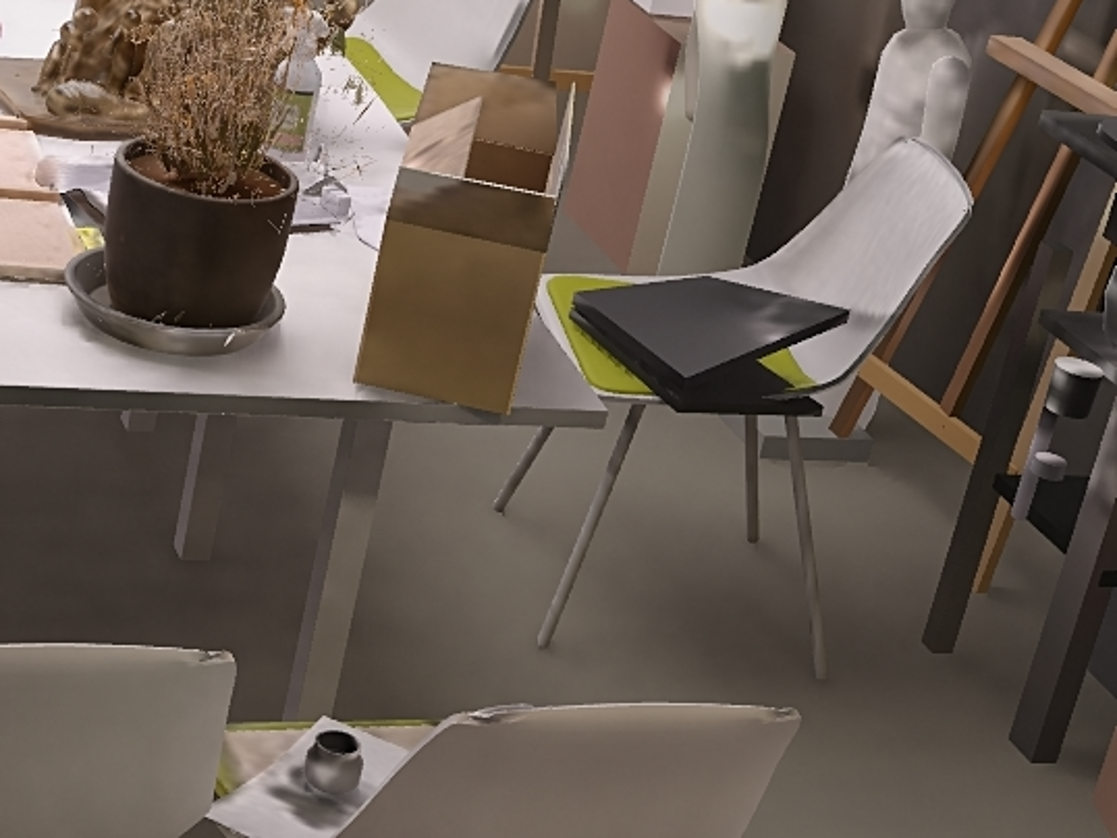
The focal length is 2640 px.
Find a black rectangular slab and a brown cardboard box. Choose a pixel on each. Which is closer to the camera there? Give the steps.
Black rectangular slab: at (704, 359), depth ≈ 401.4 cm
Brown cardboard box: at (464, 266), depth ≈ 313.1 cm
Compare the depths: 313.1 < 401.4
Answer: brown cardboard box
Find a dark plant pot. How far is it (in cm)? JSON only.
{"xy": [227, 245], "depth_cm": 313.4}
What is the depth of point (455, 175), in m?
3.13
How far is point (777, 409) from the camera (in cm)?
406.0
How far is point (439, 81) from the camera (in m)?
3.50
